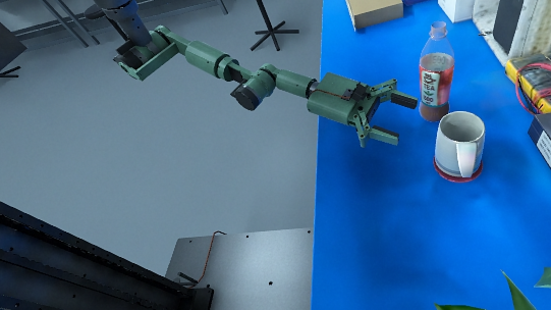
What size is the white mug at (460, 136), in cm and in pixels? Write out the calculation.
Actual size ≈ 12.2 cm
Edge pixels: (456, 176), (463, 111)
Apparent size = sqrt((463 - 456)^2 + (176 - 111)^2) = 65 px
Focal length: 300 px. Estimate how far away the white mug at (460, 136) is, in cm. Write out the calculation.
Depth = focal length * actual size / apparent size = 300 * 12.2 / 65 = 56.3 cm
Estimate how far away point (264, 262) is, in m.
0.980
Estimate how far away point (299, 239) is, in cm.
100.4
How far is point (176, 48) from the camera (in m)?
0.739
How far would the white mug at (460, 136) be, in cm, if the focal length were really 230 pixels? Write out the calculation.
Depth = focal length * actual size / apparent size = 230 * 12.2 / 65 = 43.2 cm
